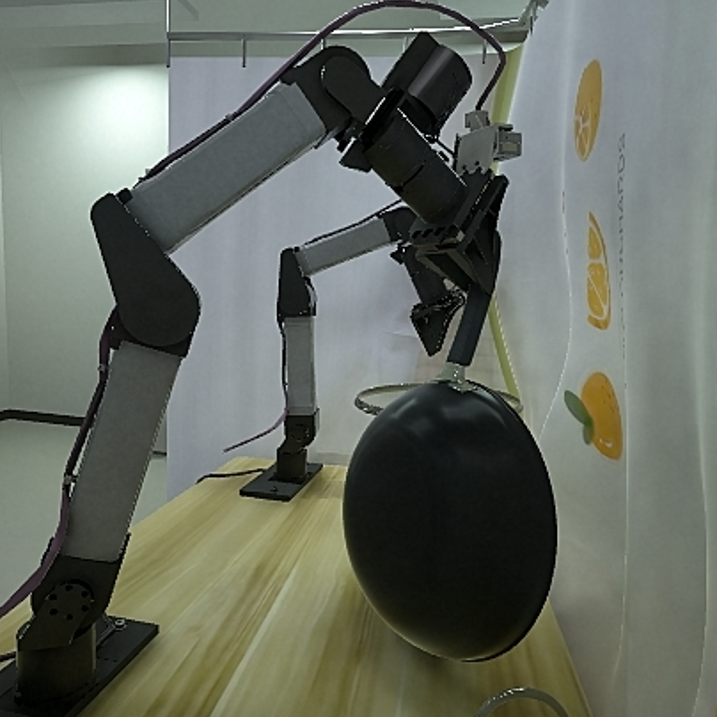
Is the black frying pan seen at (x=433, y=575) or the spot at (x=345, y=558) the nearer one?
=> the black frying pan seen at (x=433, y=575)
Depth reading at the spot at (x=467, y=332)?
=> 0.592 metres
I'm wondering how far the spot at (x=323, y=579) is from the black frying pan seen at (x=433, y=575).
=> 0.291 metres
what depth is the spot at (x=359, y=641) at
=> 0.606 metres
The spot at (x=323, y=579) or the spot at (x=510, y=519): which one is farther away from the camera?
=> the spot at (x=323, y=579)
